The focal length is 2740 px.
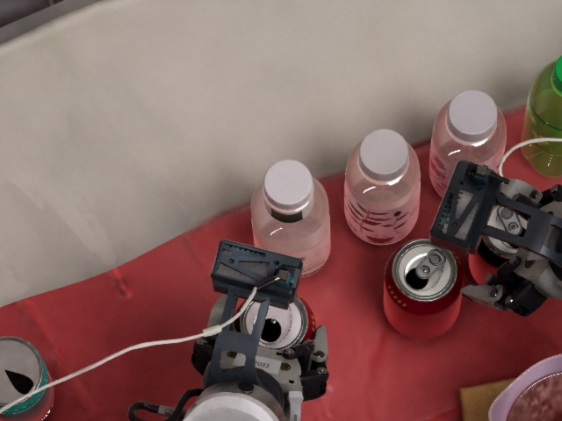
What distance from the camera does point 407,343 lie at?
2422mm

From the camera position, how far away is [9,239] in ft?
8.07

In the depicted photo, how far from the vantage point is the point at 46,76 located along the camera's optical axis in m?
2.50

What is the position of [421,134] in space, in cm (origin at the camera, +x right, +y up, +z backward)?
(12.7, 6.9, -248.0)

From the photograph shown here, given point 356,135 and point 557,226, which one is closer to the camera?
point 557,226

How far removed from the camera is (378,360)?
2418mm

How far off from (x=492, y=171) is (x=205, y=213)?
1.318ft

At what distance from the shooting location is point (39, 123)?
248.9 cm

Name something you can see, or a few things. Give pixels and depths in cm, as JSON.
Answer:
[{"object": "bottle", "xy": [370, 198], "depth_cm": 232.2}, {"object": "red can", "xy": [433, 285], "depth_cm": 232.2}]

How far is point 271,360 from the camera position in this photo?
216.6 cm

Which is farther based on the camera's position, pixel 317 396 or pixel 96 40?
pixel 96 40

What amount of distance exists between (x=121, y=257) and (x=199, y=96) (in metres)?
0.17

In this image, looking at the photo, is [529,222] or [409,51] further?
[409,51]

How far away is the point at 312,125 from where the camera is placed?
2485mm

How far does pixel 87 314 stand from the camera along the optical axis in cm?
243.7

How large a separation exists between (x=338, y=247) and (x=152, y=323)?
179 millimetres

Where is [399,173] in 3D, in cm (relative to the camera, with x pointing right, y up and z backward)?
(10.0, 3.1, -229.5)

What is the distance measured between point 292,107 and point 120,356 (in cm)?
27.8
